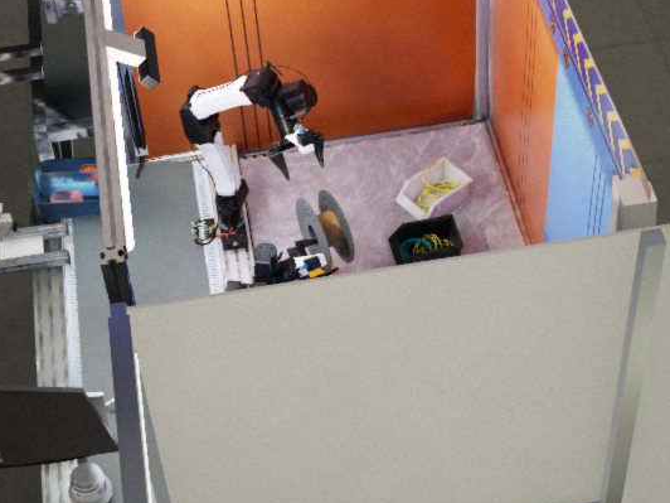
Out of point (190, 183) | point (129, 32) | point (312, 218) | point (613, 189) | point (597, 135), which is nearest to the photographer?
point (613, 189)

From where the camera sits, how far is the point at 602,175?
332.3cm

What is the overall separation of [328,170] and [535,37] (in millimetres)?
853

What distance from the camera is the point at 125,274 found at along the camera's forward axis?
2912 mm

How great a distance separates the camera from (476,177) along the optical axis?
433.9 centimetres

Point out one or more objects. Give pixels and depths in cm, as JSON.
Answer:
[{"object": "white bin", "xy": [417, 185], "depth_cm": 426.3}, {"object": "grey round spool", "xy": [336, 226], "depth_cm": 386.4}, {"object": "light grey stepped cylinder", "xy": [91, 479], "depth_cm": 360.4}]

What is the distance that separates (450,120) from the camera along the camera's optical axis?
454.5 cm

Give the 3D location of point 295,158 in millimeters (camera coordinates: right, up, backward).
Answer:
(-114, 268, -4427)

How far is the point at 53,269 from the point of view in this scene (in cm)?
419.2

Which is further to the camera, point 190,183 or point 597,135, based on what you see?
point 190,183

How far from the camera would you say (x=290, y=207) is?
4.30 m

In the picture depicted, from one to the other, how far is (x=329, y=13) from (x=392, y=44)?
220 mm

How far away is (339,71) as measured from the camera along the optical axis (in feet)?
14.20

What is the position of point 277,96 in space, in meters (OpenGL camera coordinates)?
(-0.141, 0.382, -3.806)

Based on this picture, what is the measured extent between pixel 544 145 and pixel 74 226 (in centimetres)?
133.2

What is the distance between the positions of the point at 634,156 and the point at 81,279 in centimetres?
170.1

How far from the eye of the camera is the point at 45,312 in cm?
409.4

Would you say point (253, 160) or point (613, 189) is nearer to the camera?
point (613, 189)
